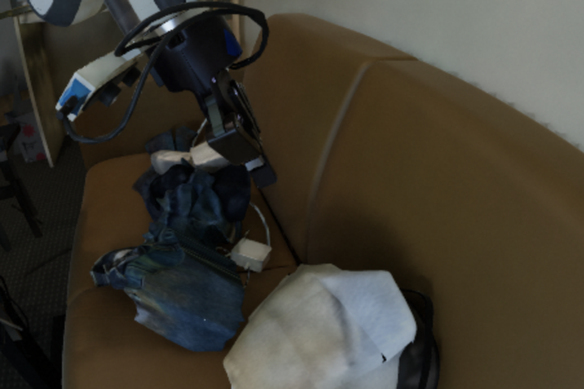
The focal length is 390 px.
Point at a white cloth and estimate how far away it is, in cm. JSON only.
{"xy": [291, 388], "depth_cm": 35.1}
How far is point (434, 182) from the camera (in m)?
0.44
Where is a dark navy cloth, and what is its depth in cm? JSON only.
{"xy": [234, 193], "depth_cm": 77.9}
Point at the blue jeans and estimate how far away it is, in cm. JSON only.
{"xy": [184, 255], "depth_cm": 61.6}
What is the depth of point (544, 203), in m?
0.31
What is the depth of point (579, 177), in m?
0.31
